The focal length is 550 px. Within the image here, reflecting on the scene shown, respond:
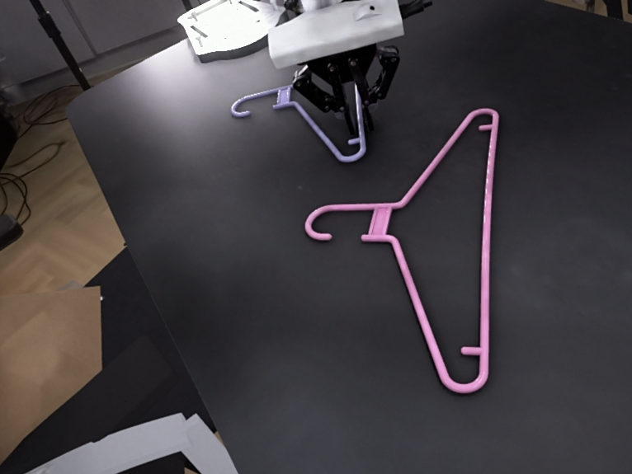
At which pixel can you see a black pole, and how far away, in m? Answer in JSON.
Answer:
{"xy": [54, 33], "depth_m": 1.422}

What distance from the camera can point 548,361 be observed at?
17.35 inches

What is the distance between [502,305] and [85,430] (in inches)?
19.00

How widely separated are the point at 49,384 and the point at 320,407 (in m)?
0.641

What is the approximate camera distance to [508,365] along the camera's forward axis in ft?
1.468

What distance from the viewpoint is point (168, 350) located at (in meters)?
0.986

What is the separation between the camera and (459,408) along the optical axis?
17.09 inches

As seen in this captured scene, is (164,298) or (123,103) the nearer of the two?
(164,298)

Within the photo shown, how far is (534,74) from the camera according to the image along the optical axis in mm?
713

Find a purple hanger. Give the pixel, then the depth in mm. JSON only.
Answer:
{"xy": [285, 95], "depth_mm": 846}

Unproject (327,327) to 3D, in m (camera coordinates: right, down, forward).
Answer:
(0.010, 0.086, 0.524)

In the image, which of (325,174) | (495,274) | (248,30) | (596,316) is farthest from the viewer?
(248,30)

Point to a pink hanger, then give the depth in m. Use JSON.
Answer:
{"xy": [379, 221], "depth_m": 0.597}

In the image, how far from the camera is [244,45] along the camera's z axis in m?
0.974

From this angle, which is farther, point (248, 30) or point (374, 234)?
point (248, 30)

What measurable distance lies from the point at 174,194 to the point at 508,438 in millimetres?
521

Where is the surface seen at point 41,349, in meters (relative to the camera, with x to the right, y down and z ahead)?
(-0.469, 0.192, 0.948)

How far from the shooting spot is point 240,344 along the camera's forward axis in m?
0.539

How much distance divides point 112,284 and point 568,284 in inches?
36.59

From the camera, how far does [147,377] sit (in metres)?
0.661
